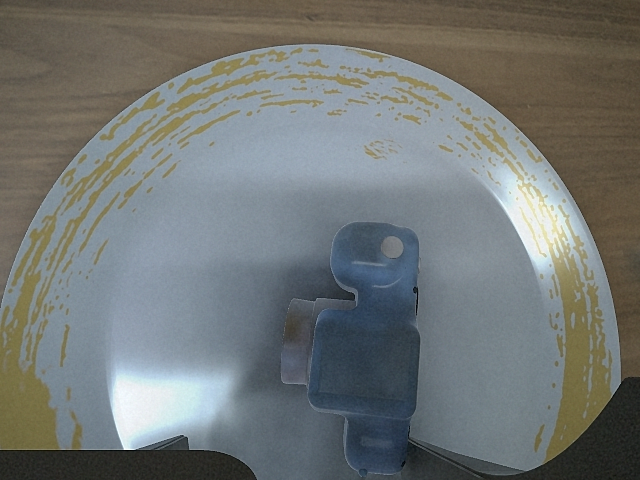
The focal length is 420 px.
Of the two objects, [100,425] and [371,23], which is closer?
[100,425]

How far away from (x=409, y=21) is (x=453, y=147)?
74mm

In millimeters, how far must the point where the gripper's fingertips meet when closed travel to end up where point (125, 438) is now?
65

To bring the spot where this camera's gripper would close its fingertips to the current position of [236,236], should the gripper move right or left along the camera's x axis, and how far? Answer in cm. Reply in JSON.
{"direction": "left", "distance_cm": 2.7}

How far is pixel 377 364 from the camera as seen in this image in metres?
0.125

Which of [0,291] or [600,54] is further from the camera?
[600,54]

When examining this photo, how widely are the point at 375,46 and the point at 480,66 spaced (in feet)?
0.202

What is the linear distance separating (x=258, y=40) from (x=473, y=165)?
0.123 m

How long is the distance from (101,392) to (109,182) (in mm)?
80

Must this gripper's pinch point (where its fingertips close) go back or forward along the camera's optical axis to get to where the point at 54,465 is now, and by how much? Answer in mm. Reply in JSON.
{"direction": "back", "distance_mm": 113}

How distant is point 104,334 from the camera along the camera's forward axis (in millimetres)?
163

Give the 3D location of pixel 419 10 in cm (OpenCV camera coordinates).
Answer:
(5.4, -12.5, 22.9)

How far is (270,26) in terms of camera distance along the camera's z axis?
20.6 cm

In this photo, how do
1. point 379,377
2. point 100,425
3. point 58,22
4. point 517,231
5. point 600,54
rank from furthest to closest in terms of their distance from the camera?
1. point 600,54
2. point 517,231
3. point 58,22
4. point 100,425
5. point 379,377

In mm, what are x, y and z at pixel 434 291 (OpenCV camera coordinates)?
(54, 24, 199)

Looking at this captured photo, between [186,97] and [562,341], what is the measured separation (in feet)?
0.684

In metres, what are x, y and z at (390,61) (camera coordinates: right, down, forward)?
(0.033, -0.084, 0.199)

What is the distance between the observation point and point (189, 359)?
0.554ft

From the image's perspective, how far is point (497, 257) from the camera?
0.211 meters

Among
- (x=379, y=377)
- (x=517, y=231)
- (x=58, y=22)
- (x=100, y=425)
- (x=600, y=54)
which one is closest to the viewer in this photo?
(x=379, y=377)

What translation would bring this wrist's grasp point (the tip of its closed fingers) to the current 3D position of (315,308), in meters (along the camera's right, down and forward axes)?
(0.007, -0.048, 0.005)

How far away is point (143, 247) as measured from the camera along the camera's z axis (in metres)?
0.172

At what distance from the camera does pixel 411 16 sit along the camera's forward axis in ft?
0.744

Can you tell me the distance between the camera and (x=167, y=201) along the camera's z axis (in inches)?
6.98

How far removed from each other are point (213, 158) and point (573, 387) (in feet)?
0.655

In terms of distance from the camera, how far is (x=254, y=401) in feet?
0.564
